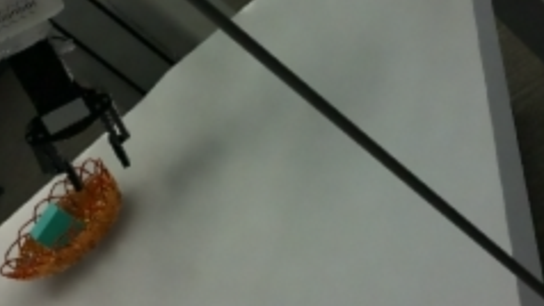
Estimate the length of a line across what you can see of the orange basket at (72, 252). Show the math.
True span ≈ 14.9 cm
Opposite edges: (11, 278), (114, 175)
Span in the image = √((114 − 11)² + (278 − 175)²) = 146 px
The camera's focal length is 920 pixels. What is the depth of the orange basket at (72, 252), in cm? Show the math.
Depth = focal length × true span ÷ span in the image = 920 × 14.9 ÷ 146 = 93.9 cm
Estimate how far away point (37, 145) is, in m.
0.86
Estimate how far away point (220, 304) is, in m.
0.64
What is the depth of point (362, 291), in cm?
52.2
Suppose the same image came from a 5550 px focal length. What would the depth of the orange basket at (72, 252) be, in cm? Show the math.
Depth = focal length × true span ÷ span in the image = 5550 × 14.9 ÷ 146 = 566.4 cm
